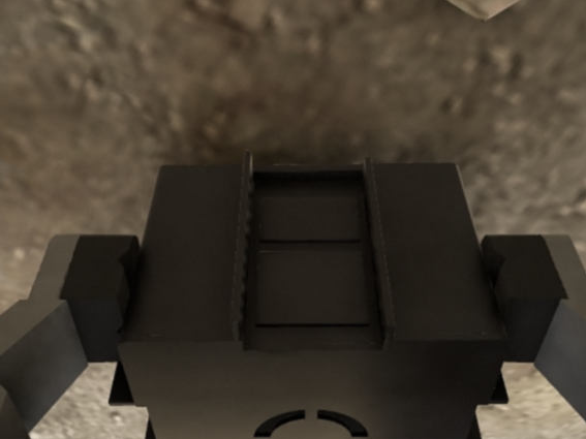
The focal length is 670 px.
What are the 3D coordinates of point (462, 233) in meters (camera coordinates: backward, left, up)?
(-0.125, -0.032, -0.003)

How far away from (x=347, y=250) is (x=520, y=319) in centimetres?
3.3

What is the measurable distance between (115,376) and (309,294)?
0.040m

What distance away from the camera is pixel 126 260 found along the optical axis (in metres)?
0.117

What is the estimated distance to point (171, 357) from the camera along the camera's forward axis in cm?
11.1

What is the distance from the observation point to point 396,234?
0.125m

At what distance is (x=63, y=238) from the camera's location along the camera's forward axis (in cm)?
11.8

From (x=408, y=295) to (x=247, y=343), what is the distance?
0.029 metres

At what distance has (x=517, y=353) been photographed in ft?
0.390

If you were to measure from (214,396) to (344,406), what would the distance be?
0.024 m

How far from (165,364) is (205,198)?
3.5 centimetres

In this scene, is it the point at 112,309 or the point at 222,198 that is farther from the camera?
the point at 222,198

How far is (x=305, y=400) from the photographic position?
0.120m

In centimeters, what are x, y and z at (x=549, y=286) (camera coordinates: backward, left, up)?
(-11.0, -4.2, -1.1)

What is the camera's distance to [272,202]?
5.30 inches

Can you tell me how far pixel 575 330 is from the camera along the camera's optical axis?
108mm

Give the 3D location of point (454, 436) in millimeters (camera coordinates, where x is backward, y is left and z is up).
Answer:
(-129, -31, -42)

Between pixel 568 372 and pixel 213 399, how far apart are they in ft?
0.201

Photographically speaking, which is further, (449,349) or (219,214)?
(219,214)

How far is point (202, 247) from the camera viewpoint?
0.405 feet
